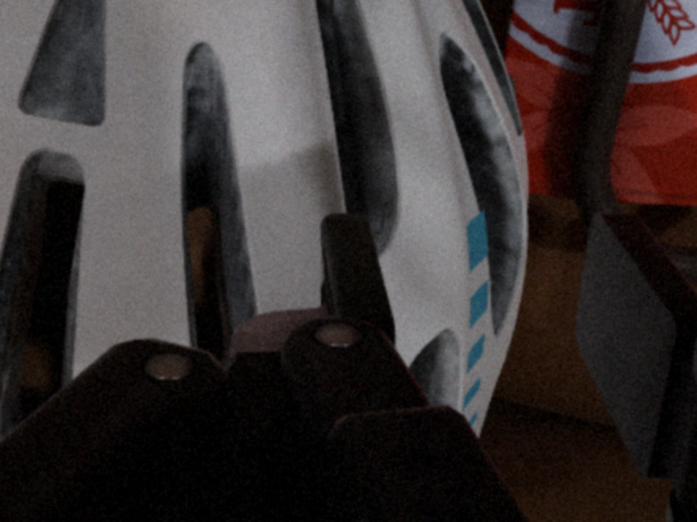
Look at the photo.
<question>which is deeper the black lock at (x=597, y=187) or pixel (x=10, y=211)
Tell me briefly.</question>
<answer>The black lock at (x=597, y=187) sits farther back.</answer>
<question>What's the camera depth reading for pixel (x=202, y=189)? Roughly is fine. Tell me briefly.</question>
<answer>Pixel (x=202, y=189) sits about 0.23 metres away.</answer>
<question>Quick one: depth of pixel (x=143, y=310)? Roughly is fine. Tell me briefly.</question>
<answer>Its depth is about 0.23 metres.</answer>
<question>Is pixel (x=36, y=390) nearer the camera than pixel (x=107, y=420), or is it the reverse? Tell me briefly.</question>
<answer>Pixel (x=107, y=420) is nearer.</answer>
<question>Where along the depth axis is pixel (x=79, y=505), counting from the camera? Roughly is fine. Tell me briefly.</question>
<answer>Pixel (x=79, y=505) sits about 0.10 metres away.</answer>
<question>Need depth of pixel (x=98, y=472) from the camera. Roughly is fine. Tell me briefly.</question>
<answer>Pixel (x=98, y=472) sits about 0.10 metres away.</answer>
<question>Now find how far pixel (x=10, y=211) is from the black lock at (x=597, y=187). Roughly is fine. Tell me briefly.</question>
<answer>The distance is about 0.34 metres.</answer>
